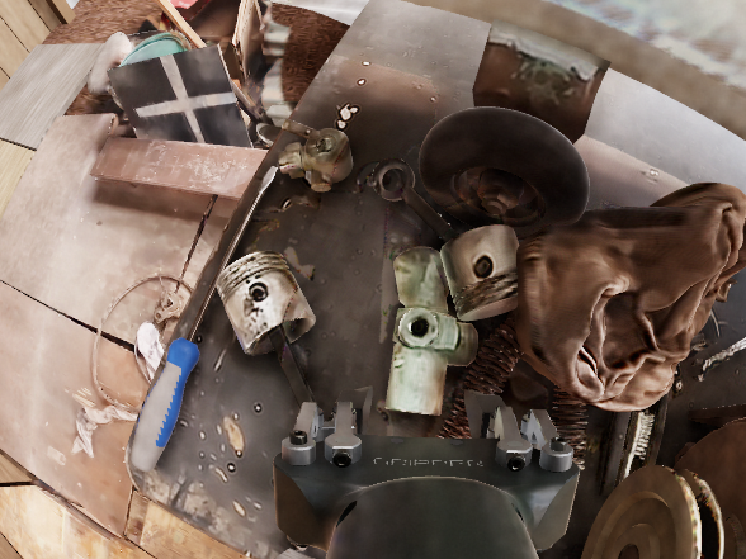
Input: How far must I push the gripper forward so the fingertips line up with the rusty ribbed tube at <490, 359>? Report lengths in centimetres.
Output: 3.0 cm.
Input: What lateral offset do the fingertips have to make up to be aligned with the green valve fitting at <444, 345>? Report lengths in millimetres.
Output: Right by 16 mm.
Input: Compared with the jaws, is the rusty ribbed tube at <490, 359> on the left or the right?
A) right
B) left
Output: A
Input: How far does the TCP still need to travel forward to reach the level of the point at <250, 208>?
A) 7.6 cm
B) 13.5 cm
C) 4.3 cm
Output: A
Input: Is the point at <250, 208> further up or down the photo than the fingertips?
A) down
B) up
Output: B
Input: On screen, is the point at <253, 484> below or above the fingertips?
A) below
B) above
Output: A
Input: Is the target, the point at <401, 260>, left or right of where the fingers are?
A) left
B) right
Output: A
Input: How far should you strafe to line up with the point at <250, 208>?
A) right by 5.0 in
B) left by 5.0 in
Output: B
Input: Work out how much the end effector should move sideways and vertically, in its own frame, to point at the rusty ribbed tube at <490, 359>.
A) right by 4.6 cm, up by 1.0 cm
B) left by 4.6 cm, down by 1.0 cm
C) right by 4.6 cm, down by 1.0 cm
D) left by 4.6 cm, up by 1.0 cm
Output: A
